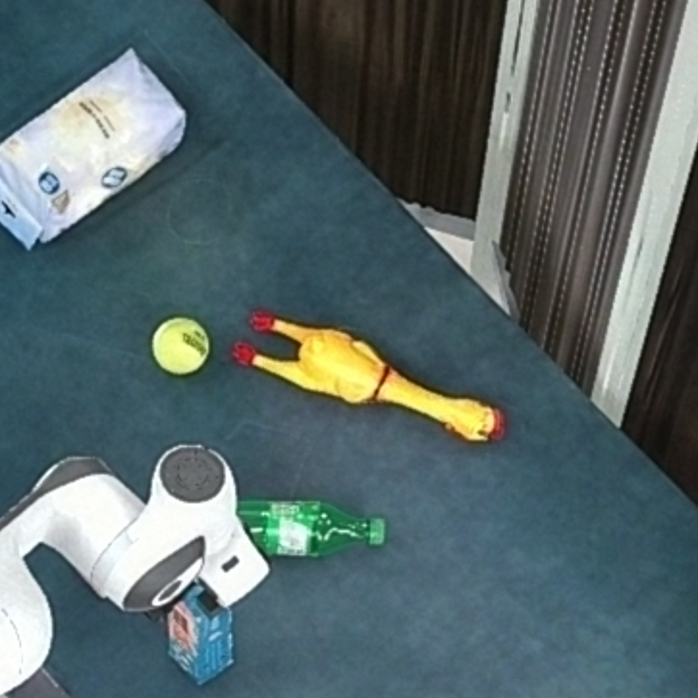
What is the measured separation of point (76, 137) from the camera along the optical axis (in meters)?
4.144

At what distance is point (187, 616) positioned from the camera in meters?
3.757

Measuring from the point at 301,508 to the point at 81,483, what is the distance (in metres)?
0.548

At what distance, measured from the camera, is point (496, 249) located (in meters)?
4.872

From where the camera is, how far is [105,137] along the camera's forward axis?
4146 millimetres

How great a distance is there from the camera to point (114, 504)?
3456 mm

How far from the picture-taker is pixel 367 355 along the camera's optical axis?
13.290ft

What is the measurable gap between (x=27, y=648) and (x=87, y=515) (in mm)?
234

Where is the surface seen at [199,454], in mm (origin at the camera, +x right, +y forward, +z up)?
(-154, 3451, -108)

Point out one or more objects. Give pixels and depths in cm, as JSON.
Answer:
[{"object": "white tissue pack", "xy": [58, 166], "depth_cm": 412.7}, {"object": "yellow tennis ball", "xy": [186, 342], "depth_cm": 404.7}, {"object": "yellow rubber chicken", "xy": [367, 369], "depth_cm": 404.0}]

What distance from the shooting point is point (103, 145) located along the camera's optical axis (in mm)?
4141

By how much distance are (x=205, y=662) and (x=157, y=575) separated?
465mm

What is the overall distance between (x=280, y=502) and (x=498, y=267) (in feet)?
3.223

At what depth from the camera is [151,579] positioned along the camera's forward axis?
3431mm

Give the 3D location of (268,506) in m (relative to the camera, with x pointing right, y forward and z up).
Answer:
(-0.095, 3.964, -0.186)
